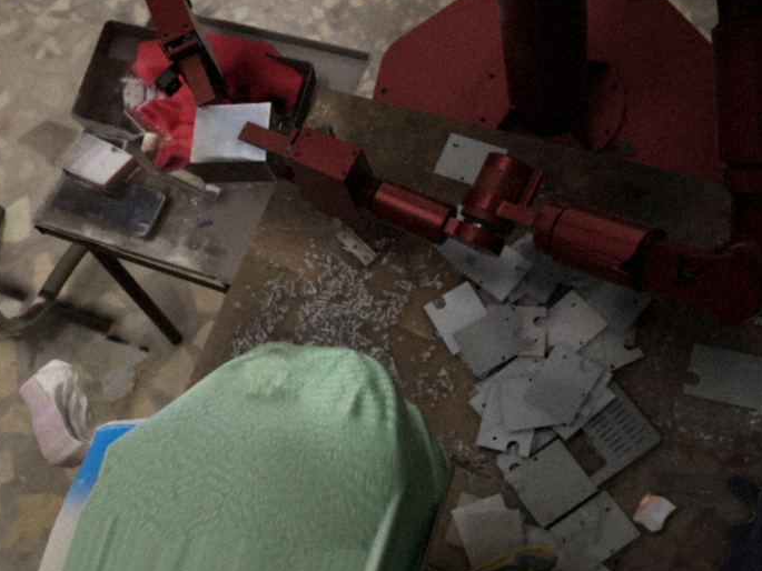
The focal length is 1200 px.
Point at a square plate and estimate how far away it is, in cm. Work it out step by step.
Location: (554, 467)
Edge pixels: (523, 502), (578, 464)
Span in pixels = √((578 - 523)² + (502 - 464)²) = 67 px
True span ≈ 7.5 cm
Depth = focal length × true span / span in pixels = 1200 × 7.5 / 67 = 134.3 cm
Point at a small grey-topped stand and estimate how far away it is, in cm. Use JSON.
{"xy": [140, 300], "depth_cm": 212.0}
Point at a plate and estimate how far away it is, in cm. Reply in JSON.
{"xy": [533, 417], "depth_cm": 135.1}
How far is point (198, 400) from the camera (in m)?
1.013
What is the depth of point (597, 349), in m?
1.371
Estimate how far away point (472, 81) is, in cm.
213.0
